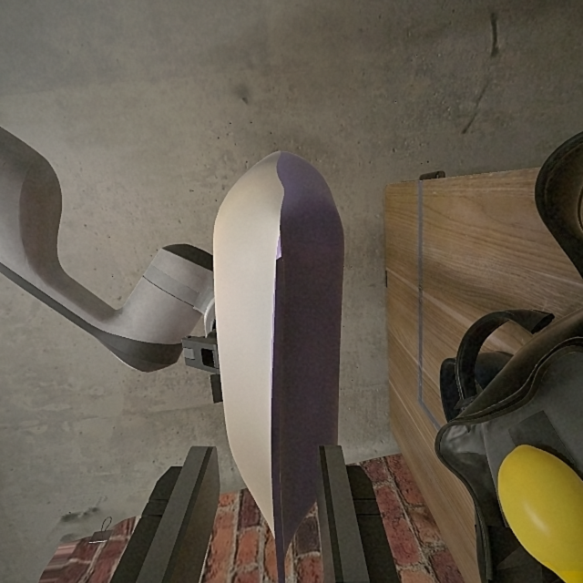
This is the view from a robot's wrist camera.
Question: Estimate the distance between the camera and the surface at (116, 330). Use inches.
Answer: 16.3 inches

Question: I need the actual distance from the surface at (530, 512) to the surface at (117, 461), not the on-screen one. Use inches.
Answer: 46.0 inches

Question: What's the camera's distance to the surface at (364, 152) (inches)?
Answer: 32.3 inches

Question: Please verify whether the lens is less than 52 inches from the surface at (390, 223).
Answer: yes

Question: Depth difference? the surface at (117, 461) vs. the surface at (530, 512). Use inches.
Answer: 32.8 inches

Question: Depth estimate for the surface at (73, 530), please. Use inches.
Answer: 44.5 inches

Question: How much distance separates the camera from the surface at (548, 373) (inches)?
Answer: 10.4 inches

